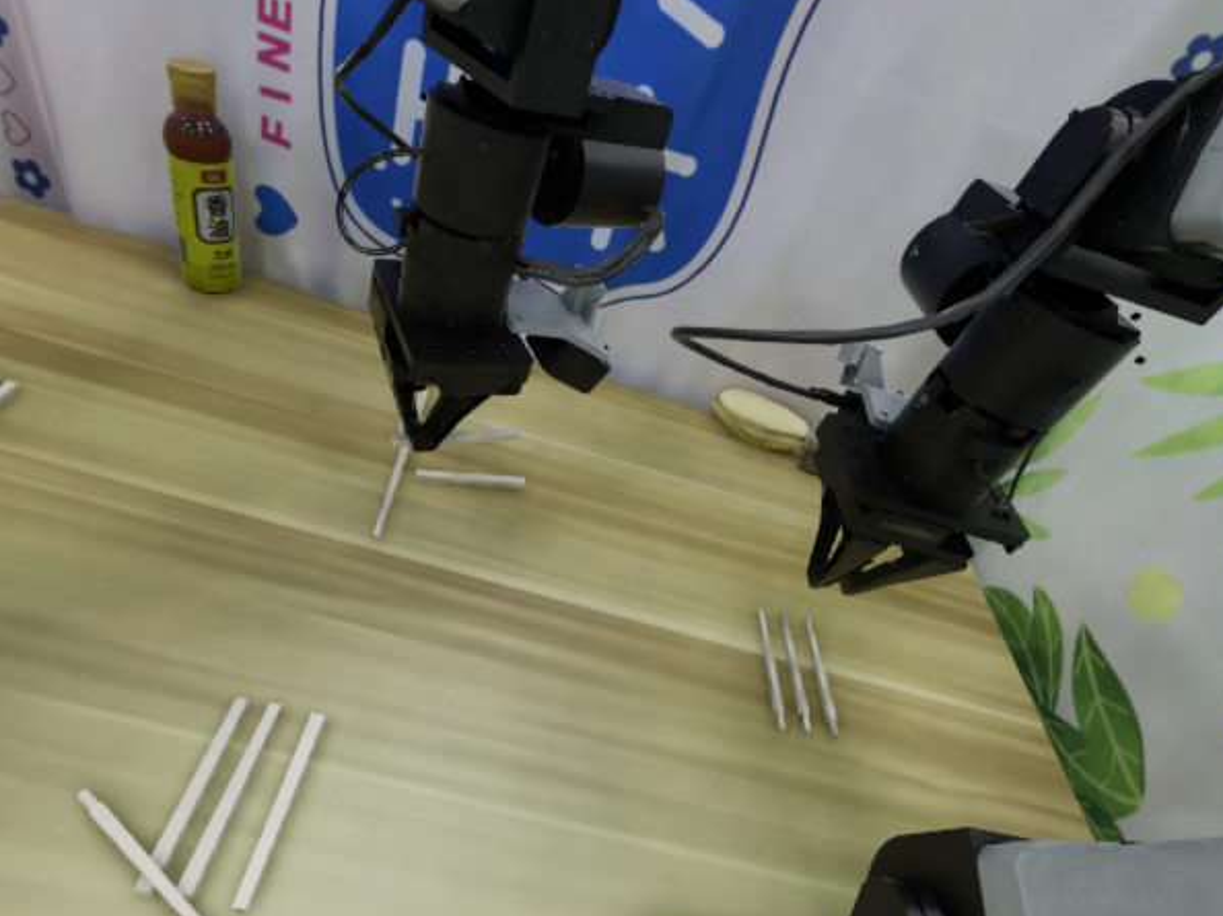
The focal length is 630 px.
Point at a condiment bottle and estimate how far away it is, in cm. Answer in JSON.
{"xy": [190, 175], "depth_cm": 51.3}
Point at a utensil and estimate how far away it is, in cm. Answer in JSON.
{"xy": [764, 423], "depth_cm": 63.7}
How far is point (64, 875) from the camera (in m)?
0.264
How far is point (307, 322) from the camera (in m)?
0.597
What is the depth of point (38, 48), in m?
0.528
